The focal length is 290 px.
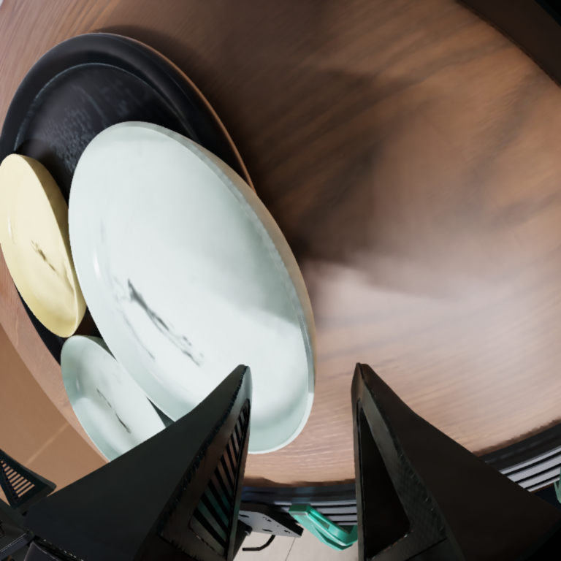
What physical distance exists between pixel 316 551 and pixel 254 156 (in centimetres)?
152.1

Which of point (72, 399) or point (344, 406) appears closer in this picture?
point (344, 406)

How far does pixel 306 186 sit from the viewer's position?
117 millimetres

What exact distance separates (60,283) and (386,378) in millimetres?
285

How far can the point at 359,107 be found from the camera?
0.313 ft

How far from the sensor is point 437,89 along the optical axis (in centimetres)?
8.1

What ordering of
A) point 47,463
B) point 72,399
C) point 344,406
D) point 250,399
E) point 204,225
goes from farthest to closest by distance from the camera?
point 47,463, point 72,399, point 344,406, point 204,225, point 250,399

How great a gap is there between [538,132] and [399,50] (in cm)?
6.5

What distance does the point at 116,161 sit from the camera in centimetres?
12.6

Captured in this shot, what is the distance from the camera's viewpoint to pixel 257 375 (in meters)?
0.134

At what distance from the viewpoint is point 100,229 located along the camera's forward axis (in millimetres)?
164

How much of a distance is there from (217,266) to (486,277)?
11.7cm

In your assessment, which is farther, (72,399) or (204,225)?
(72,399)

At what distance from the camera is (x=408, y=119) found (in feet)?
0.297

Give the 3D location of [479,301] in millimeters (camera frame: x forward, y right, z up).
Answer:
(108, 90, -9)

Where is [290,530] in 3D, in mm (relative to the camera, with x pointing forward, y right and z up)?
(217, 10, -259)

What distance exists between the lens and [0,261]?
322 mm
